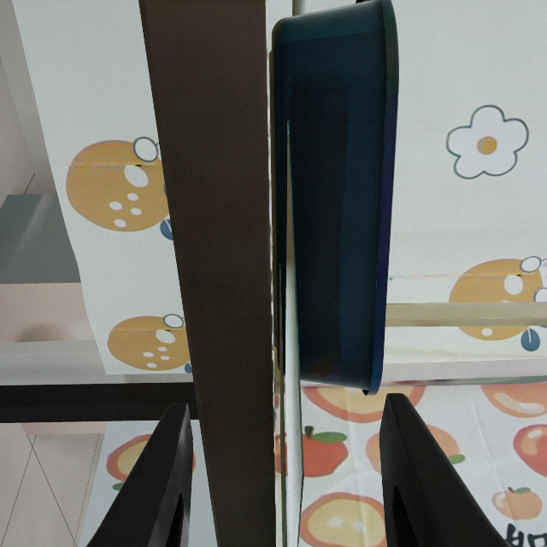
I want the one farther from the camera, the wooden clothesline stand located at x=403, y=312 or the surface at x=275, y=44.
It would be the wooden clothesline stand located at x=403, y=312.

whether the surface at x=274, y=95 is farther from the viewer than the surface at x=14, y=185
nope

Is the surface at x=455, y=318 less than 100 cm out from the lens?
yep

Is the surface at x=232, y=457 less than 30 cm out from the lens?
yep

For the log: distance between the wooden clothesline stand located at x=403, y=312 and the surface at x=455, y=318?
~5.5 cm

